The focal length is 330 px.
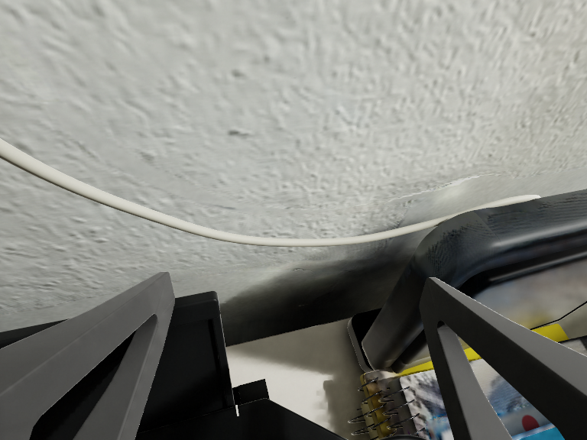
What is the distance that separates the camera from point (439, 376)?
103mm

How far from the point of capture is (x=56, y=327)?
72mm

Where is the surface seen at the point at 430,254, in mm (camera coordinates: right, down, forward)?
(74, 19, 177)

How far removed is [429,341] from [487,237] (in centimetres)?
8.1

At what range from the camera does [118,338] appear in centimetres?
8.3

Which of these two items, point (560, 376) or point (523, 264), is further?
point (523, 264)

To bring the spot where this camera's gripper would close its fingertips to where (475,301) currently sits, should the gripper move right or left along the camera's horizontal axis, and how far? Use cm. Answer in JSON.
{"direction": "right", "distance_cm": 4.9}

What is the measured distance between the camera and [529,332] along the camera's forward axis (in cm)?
7.4

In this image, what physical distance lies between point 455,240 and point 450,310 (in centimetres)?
8.3

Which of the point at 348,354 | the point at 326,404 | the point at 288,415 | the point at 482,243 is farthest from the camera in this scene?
the point at 348,354

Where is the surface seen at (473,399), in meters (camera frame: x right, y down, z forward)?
(0.051, 0.050, 0.092)

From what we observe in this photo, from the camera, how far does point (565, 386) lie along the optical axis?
0.057m

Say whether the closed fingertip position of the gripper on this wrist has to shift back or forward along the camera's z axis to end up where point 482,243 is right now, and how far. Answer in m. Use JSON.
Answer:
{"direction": "forward", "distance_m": 0.045}

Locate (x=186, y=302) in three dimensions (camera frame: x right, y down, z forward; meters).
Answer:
(-0.039, 0.030, 0.120)

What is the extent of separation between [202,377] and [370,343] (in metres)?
0.173

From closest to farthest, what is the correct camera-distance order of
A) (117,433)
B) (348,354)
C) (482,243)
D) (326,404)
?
(117,433) → (482,243) → (326,404) → (348,354)

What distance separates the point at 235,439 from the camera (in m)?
0.134

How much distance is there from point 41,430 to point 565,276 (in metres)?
0.281

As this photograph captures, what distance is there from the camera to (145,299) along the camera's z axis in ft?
0.314

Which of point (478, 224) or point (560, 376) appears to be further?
point (478, 224)

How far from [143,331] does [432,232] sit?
146mm

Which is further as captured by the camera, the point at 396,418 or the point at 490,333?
the point at 396,418

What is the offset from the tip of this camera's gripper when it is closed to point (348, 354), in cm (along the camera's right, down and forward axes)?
(5.0, 10.2, 19.1)

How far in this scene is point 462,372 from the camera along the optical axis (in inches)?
3.80

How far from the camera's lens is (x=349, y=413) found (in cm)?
28.0

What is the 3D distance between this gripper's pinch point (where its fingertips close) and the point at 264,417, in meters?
0.065

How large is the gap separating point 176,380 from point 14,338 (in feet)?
0.187
